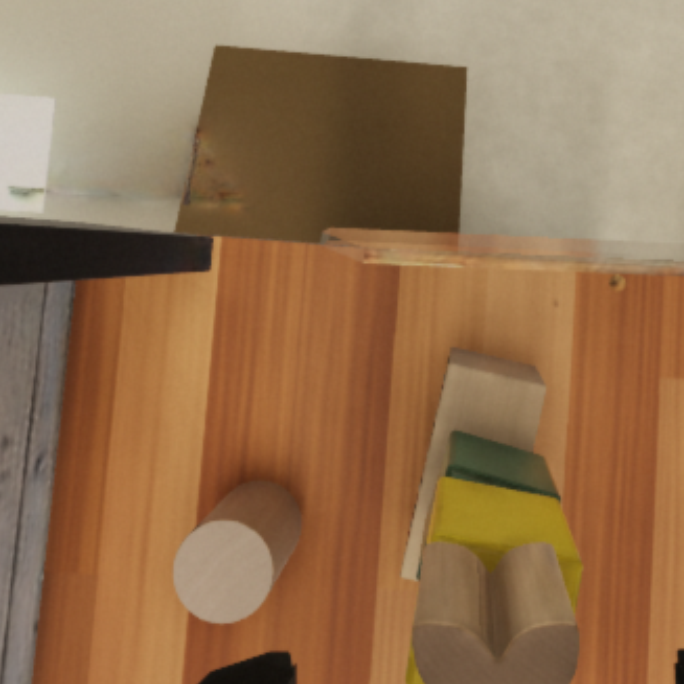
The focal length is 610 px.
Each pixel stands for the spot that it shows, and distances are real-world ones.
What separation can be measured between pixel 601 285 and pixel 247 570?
13.4 centimetres

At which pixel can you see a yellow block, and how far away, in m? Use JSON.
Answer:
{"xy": [517, 519], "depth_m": 0.131}

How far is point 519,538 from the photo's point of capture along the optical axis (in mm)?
123

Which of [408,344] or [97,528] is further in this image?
[97,528]

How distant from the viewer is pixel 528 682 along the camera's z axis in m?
0.10

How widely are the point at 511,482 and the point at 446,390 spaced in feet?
0.12

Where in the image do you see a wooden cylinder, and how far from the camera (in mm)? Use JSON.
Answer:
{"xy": [237, 532], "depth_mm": 193}

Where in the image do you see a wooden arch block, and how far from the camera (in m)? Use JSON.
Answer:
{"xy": [494, 390], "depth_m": 0.175}

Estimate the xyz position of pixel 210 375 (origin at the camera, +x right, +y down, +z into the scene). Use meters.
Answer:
(-0.041, 0.009, 0.222)

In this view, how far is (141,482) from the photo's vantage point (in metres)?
0.23

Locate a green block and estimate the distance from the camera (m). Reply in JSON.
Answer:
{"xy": [490, 457], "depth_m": 0.162}

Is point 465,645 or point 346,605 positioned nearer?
point 465,645

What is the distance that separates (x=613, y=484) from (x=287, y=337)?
0.386 ft

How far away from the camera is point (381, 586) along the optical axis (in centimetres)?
22.0

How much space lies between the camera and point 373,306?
20.8 centimetres

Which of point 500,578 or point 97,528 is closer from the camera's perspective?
point 500,578

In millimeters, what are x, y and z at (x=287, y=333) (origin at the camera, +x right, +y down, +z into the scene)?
(-16, -4, 215)

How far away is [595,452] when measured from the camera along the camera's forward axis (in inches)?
7.86

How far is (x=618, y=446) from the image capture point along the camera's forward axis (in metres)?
0.20

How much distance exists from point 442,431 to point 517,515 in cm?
4.8

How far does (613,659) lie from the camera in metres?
0.21
